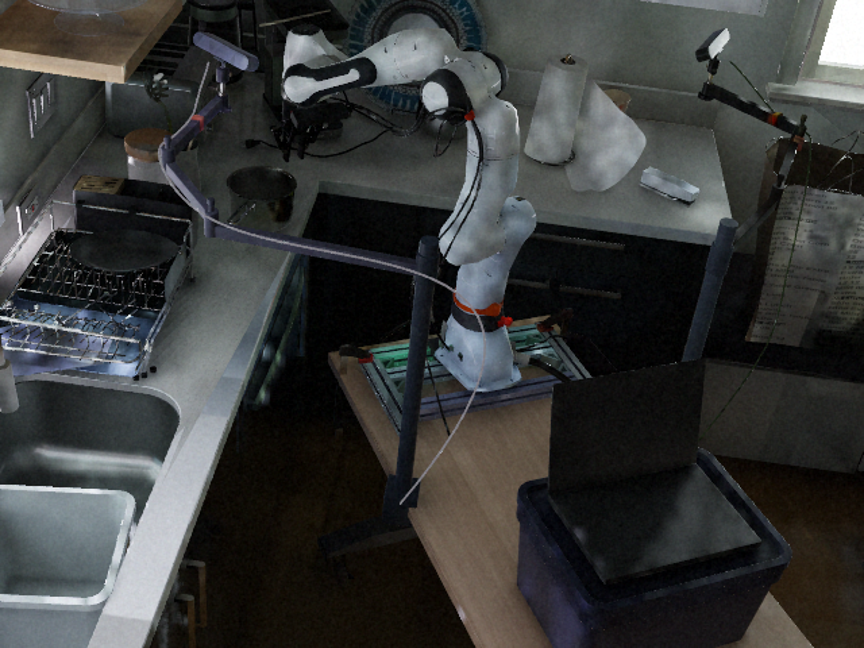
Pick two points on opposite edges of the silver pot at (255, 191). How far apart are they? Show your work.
Real size ≈ 15.6 cm
Edges: (229, 199), (293, 199)
Size in pixels = 293 - 229 = 64 px
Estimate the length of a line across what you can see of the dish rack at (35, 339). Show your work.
Real size ≈ 33.9 cm
Edges: (14, 287), (176, 292)
Size in pixels = √((176 - 14)² + (292 - 287)²) = 162 px
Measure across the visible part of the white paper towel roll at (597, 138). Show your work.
Real size ≈ 32.9 cm
Edges: (538, 95), (634, 165)
Size in pixels = √((634 - 538)² + (165 - 95)²) = 119 px
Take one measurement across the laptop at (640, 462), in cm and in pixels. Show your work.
Real size ≈ 35.2 cm
Edges: (618, 372), (666, 569)
Size in pixels = √((666 - 618)² + (569 - 372)²) = 203 px
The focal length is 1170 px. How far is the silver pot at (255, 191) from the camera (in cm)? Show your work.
Distance = focal length · real size / size in pixels = 1170 · 15.6 / 64 = 285.2 cm
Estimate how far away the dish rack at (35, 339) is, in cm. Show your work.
Distance = focal length · real size / size in pixels = 1170 · 33.9 / 162 = 244.8 cm
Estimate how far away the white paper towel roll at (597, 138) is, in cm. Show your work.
Distance = focal length · real size / size in pixels = 1170 · 32.9 / 119 = 323.5 cm
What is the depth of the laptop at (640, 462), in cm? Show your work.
Distance = focal length · real size / size in pixels = 1170 · 35.2 / 203 = 202.9 cm
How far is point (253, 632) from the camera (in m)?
3.048
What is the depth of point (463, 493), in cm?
246.6
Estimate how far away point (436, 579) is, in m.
3.251
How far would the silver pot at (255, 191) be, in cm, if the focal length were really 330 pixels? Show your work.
Distance = focal length · real size / size in pixels = 330 · 15.6 / 64 = 80.4 cm
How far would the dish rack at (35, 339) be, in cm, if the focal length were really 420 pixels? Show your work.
Distance = focal length · real size / size in pixels = 420 · 33.9 / 162 = 87.9 cm
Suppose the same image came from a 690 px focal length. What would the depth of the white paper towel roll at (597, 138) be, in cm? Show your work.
Distance = focal length · real size / size in pixels = 690 · 32.9 / 119 = 190.8 cm
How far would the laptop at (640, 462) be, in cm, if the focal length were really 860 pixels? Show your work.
Distance = focal length · real size / size in pixels = 860 · 35.2 / 203 = 149.1 cm
